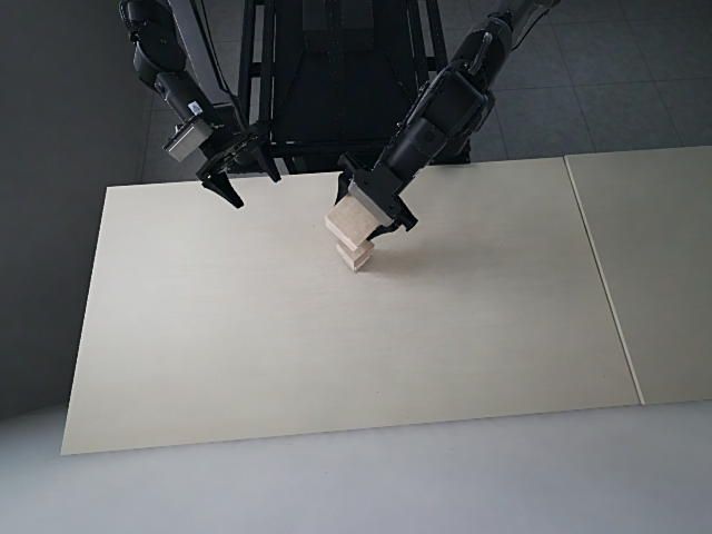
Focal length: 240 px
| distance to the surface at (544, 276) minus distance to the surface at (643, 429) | 7.5 inches |
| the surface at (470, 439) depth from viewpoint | 19.5 inches |
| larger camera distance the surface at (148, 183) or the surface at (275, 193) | the surface at (148, 183) |
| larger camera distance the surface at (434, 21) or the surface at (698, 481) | the surface at (434, 21) |
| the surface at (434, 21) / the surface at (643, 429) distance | 50.7 inches |
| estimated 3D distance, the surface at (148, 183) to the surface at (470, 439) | 82.6 inches |
